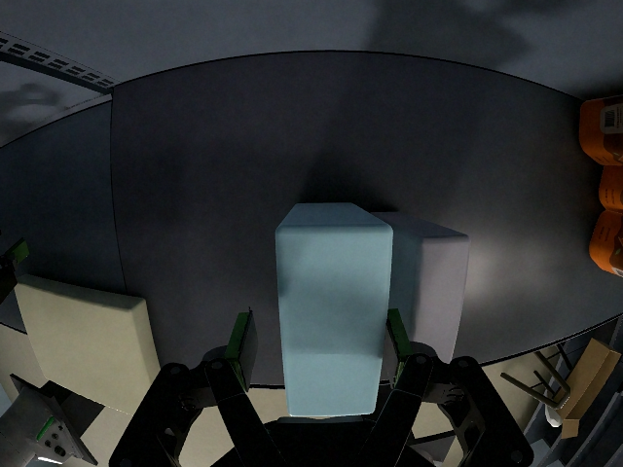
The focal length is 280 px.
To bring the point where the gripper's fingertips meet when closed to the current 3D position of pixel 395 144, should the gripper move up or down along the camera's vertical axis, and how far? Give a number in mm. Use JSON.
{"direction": "up", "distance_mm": 131}

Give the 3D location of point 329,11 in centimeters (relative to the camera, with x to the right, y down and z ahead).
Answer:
(1.3, -16.3, 15.8)

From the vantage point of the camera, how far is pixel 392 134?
24.1 cm

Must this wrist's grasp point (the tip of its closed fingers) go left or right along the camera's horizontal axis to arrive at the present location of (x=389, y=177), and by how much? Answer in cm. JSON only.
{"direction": "right", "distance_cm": 6.9}

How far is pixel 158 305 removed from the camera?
274 mm

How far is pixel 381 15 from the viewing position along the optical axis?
15.9cm

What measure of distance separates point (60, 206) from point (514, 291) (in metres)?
0.576

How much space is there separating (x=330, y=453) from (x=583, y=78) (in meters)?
0.397

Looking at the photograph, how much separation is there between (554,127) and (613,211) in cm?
16.6

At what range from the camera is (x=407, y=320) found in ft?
0.500

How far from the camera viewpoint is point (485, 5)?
120mm

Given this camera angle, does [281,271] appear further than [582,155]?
No

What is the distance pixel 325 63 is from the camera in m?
0.228

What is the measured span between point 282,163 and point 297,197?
0.111 ft

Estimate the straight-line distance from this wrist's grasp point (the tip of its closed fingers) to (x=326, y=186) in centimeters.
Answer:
13.2

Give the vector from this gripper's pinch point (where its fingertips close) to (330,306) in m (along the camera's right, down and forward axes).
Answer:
(0.005, -0.013, -0.025)

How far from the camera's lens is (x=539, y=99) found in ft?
0.745

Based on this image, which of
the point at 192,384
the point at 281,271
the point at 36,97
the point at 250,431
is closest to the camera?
the point at 250,431

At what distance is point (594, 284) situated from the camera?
27.3 centimetres

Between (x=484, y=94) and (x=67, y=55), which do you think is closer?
(x=67, y=55)

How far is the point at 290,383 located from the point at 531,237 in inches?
12.09

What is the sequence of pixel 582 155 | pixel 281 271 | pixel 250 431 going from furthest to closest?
pixel 582 155 → pixel 281 271 → pixel 250 431

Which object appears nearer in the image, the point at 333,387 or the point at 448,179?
the point at 333,387

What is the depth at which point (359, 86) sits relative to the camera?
23.2 centimetres

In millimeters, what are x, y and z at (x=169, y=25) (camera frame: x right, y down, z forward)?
(-107, -157, 150)

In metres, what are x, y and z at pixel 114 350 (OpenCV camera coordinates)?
(-0.231, 0.138, 0.249)

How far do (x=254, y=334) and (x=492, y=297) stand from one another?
27.4cm
